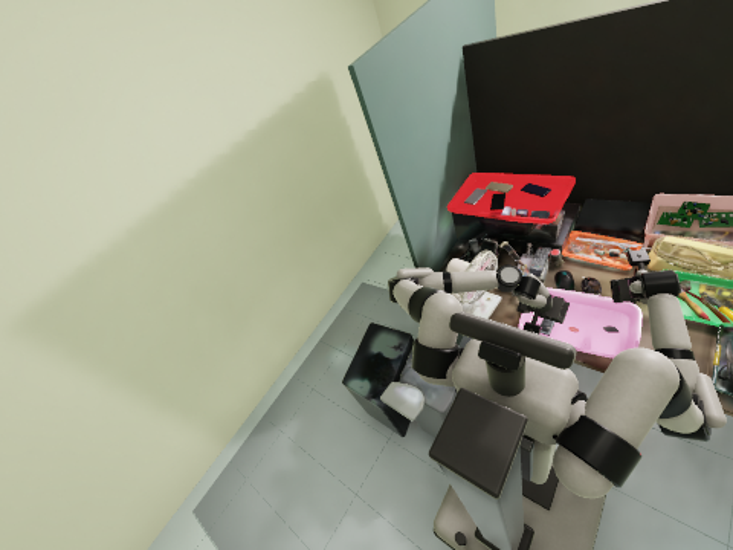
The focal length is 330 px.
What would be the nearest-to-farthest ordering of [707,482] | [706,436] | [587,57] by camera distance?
[706,436]
[587,57]
[707,482]

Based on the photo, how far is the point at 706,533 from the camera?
1.236m

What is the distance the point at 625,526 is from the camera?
1304 millimetres

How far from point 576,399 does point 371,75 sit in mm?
906

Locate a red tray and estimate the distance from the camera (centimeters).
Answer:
(559, 194), 134.1 centimeters

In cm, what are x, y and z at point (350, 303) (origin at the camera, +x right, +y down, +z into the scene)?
(-12.9, 21.4, 252.1)

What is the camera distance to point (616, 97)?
1.156 m

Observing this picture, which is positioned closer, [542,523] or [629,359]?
[629,359]

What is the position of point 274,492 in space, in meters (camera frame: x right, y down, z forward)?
(-0.504, 1.176, 1.762)

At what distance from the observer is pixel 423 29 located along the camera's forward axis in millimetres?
1069

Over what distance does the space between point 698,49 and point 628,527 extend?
1.598m

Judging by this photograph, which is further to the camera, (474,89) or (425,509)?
(425,509)

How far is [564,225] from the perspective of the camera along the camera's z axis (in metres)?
1.354

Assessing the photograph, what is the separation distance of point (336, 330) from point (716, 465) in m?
1.885

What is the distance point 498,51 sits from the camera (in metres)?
1.227

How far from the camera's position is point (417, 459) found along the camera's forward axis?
1664 millimetres

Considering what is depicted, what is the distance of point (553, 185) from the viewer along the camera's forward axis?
1387 mm

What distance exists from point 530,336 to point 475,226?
105.6 centimetres

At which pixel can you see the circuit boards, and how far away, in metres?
(669, 220), 1.217 metres
